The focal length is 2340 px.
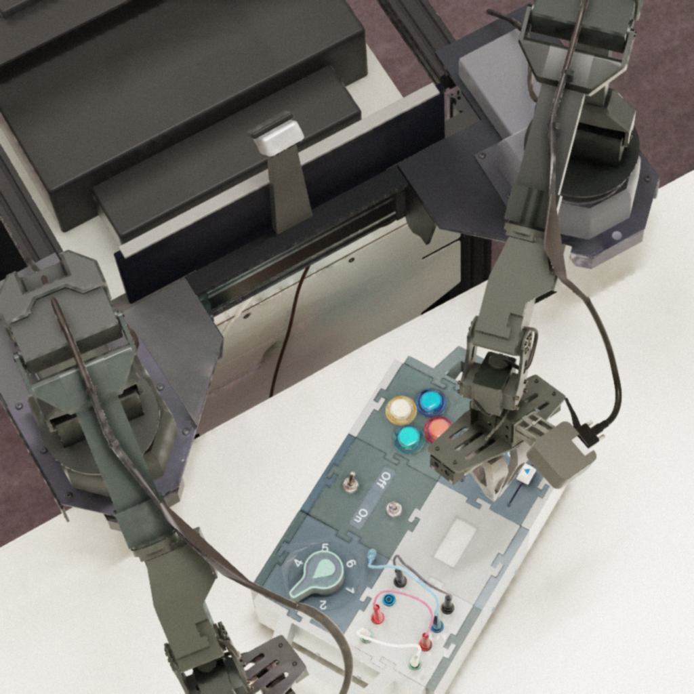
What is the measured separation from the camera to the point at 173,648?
2.070 meters

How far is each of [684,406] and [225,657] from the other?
686 millimetres

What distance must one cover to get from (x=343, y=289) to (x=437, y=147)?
0.279 metres

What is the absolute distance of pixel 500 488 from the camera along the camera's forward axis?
7.570 feet

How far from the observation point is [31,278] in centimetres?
207.8

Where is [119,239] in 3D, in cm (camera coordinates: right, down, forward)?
(-26.3, -12.4, 270.3)

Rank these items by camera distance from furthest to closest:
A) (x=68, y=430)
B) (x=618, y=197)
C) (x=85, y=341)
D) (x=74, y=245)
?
(x=74, y=245)
(x=618, y=197)
(x=68, y=430)
(x=85, y=341)

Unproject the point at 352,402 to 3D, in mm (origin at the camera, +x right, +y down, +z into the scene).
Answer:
(6, 62, 2608)

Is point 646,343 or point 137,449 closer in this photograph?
point 137,449

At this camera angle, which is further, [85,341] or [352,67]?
[352,67]

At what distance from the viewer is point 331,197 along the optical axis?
259.7cm

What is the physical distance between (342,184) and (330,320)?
1.063 feet

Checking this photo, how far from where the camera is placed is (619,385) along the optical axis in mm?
2241

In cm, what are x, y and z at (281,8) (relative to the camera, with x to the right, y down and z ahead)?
(-7.7, -40.0, 276.5)

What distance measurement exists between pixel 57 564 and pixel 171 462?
18.9 cm

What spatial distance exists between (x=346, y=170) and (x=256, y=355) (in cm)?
36.5

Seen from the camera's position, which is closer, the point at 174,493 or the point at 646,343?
the point at 174,493

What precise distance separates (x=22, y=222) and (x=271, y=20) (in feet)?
1.312

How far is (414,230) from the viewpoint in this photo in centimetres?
268.8

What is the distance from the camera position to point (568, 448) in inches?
86.31

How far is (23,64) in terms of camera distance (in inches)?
108.24

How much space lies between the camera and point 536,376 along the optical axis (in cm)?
230.4

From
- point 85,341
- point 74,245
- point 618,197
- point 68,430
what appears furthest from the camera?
point 74,245
